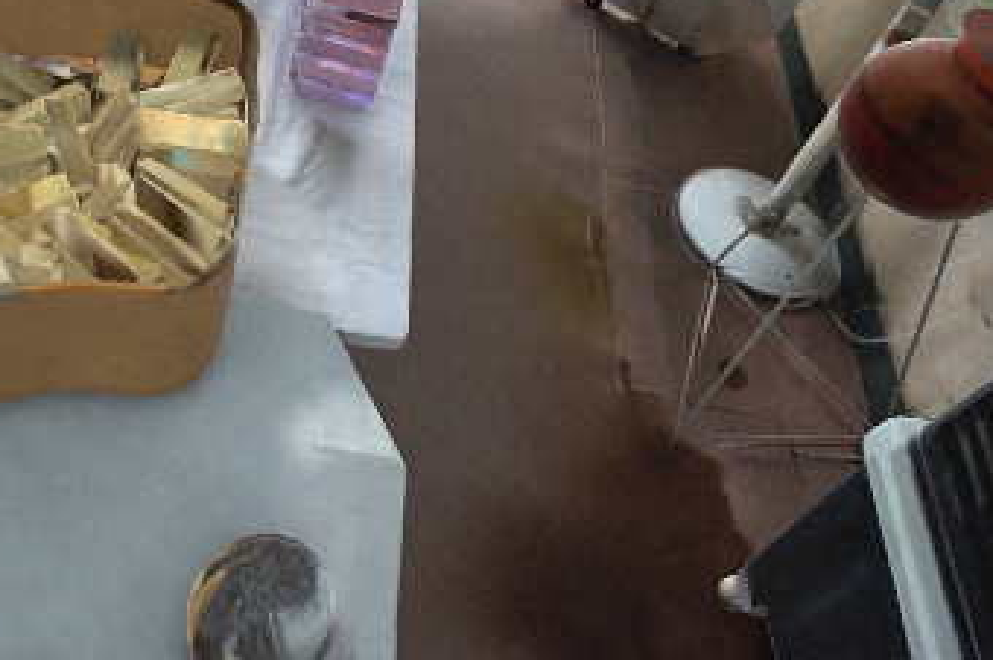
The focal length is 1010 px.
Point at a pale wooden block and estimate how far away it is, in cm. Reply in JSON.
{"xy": [194, 135], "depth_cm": 101.9}
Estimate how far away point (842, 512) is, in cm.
160.3
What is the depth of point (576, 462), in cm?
199.0
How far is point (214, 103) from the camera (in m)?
1.093
